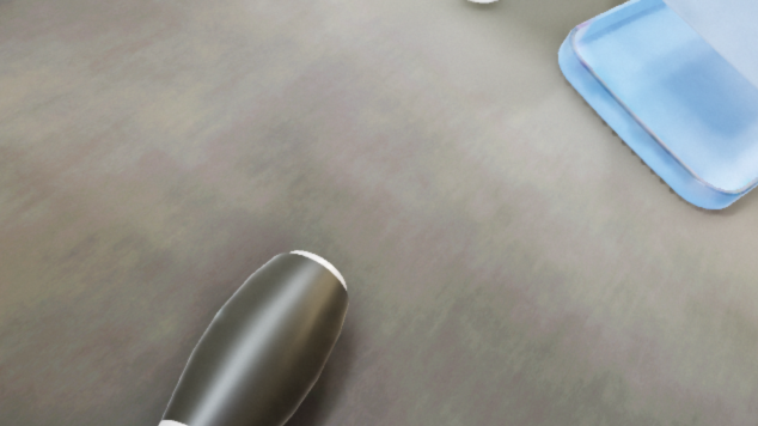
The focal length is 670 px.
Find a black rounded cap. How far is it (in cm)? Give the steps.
Position in the image: (249, 353)
Edges: (207, 328), (307, 394)
Span in the image = √((307 − 207)² + (394 − 328)²) = 120 px
Physical span ≈ 2.2 cm
Depth = focal length × physical span ÷ span in the image = 670 × 2.2 ÷ 120 = 12.3 cm
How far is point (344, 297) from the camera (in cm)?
13.7
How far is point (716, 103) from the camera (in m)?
0.239
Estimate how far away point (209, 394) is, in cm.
11.6
